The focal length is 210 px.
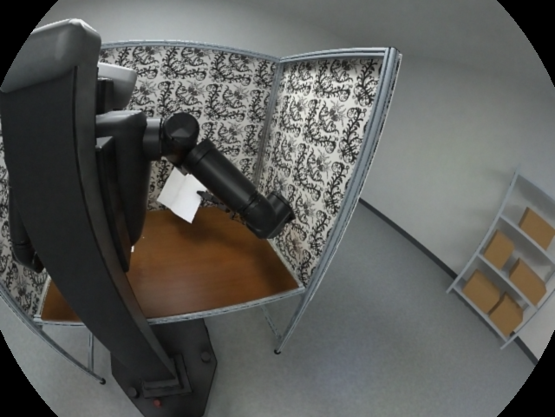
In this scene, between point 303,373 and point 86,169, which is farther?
point 303,373

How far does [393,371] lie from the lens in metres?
1.073

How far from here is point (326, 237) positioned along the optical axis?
774 millimetres

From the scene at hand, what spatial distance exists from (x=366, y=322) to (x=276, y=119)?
5.608 feet

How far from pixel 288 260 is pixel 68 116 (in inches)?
39.67

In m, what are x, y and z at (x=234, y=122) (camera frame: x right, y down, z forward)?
(-0.229, -0.460, 1.030)

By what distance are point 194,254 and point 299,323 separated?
3.381 ft

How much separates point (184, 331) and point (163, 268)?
0.455m

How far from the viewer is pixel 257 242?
104.2cm

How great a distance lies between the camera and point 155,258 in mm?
787

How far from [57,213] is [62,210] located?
1.1 cm

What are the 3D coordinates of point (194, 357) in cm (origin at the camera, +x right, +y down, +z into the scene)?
(-41.9, 75.3, 81.0)

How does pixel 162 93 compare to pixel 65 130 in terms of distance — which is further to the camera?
pixel 162 93

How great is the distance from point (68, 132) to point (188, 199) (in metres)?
0.761

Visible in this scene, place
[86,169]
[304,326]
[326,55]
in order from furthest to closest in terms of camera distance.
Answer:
1. [304,326]
2. [326,55]
3. [86,169]

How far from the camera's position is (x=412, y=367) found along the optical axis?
108.7cm

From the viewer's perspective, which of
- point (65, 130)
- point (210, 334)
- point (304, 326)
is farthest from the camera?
point (304, 326)

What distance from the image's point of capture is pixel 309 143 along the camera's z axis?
0.833m

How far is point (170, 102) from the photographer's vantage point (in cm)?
81.1

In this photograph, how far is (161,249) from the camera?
0.841 meters

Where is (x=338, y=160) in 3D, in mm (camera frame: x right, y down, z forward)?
(214, -168, 695)

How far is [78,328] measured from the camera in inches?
32.18

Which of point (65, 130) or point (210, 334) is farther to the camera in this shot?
point (210, 334)
